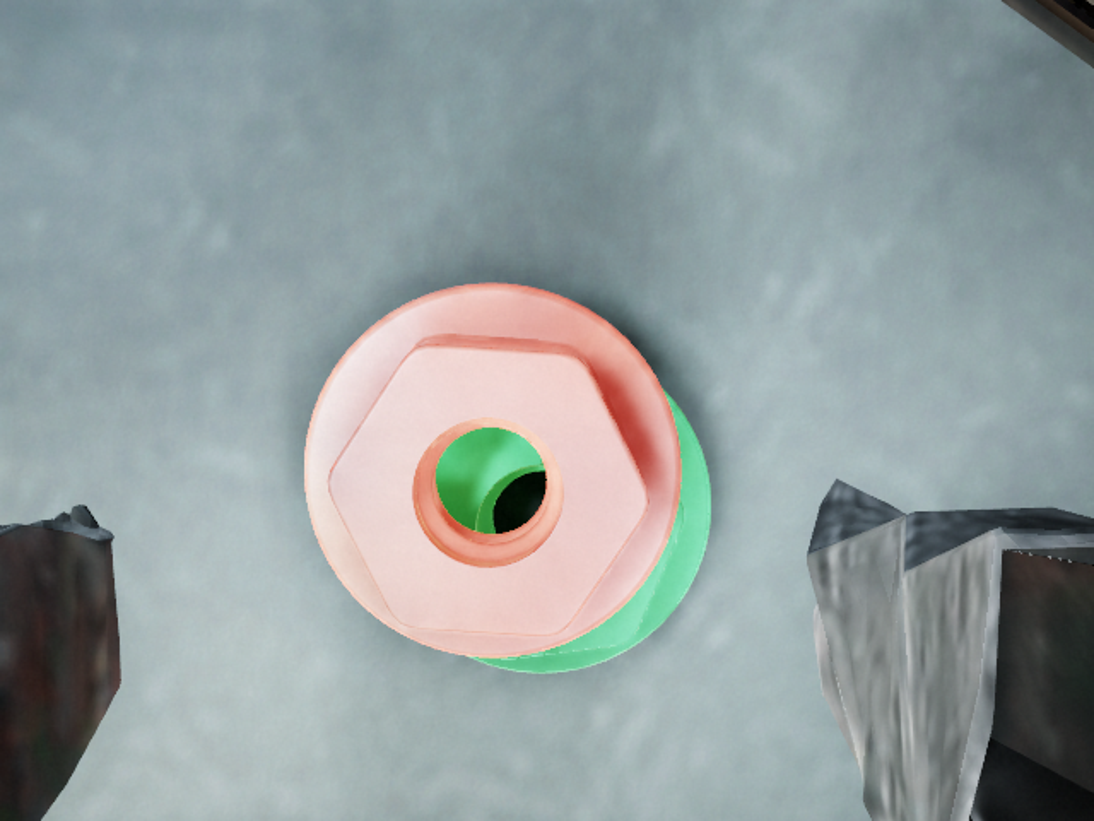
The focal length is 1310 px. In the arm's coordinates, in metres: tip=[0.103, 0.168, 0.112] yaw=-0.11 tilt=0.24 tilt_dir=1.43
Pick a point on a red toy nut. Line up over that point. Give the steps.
Red toy nut: at (358, 486)
Spot straight below the gripper: (477, 492)
Gap right in the image ≈ -0.009 m
Gap up in the image ≈ 0.003 m
Image right, in the arm's axes = (cos(yaw), sin(yaw)) = (cos(-0.11), sin(-0.11)) = (0.994, -0.110)
Image up, in the arm's axes = (-sin(yaw), cos(yaw)) = (0.110, 0.994)
Move = gap right · image right + gap up · image up = -0.009 · (0.994, -0.110) + 0.003 · (0.110, 0.994) = (-0.009, 0.004) m
Goal = tip + move = (0.103, 0.168) + (-0.009, 0.004) = (0.094, 0.172) m
Distance to move = √((-0.009)² + 0.004²) = 0.010 m
Lined up to begin with (within 0.02 m)? 0.010 < 0.02, so yes
